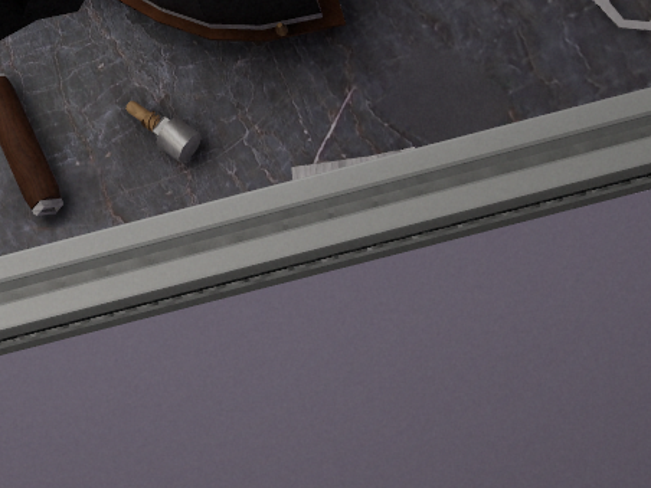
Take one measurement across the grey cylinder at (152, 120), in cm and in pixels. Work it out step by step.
Actual size ≈ 6.3 cm
Opposite edges: (127, 103), (194, 150)
Size in the image = √((194 - 127)² + (150 - 103)²) = 82 px
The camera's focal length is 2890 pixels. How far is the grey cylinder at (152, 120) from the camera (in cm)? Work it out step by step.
Depth = focal length · actual size / size in the image = 2890 · 6.3 / 82 = 222.0 cm
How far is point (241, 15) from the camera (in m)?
2.144
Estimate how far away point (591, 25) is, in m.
2.153
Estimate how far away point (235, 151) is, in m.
2.174
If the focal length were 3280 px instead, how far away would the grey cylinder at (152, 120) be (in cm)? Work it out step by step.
Depth = focal length · actual size / size in the image = 3280 · 6.3 / 82 = 252.0 cm
